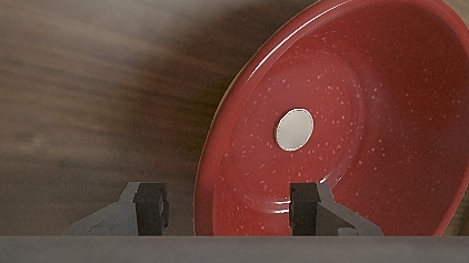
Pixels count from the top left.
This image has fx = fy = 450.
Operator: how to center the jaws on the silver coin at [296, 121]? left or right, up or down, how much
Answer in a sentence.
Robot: Move 3.3 cm right and 0.6 cm up.
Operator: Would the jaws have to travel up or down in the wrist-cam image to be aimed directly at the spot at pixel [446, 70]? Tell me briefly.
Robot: Up, in its own frame.
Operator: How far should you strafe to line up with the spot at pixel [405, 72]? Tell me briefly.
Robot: Looks like 9.1 cm right.
